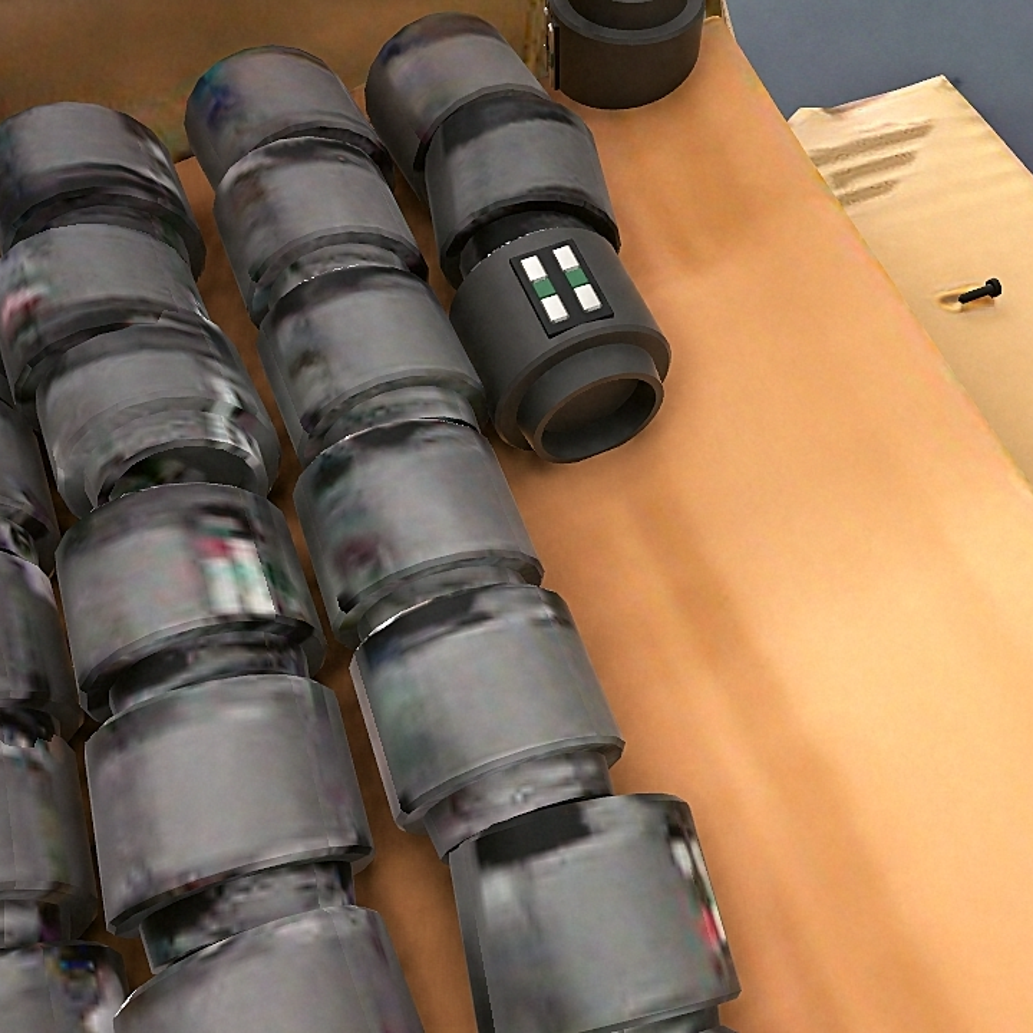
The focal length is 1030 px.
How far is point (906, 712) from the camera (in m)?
0.131
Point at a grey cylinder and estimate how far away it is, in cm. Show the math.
Position in the image: (482, 670)
Opposite edges: (376, 757), (593, 667)
Apparent size = √((593 − 376)² + (757 − 667)²) = 235 px
Physical size ≈ 2.6 cm
Depth = focal length × physical size / apparent size = 1030 × 2.6 / 235 = 11.4 cm
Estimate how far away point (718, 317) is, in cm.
16.0
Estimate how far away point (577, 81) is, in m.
0.178
